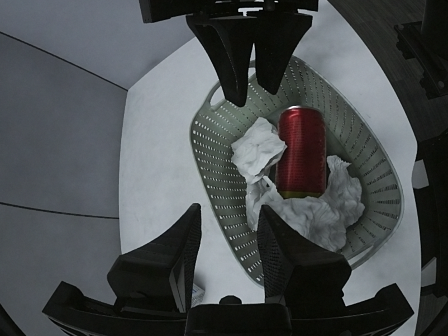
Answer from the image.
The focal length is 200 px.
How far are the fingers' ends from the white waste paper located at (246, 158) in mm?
120
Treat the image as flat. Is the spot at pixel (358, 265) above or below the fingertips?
below
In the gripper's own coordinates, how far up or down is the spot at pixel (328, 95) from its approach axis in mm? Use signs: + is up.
79
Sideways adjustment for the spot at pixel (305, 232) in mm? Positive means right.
62
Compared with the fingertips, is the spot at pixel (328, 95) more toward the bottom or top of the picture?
top
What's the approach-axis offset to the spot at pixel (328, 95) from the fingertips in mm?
76
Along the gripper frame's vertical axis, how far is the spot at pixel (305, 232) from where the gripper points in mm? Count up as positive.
-28
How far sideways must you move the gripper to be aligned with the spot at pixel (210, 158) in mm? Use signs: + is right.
-22
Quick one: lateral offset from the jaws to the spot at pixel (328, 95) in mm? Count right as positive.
96
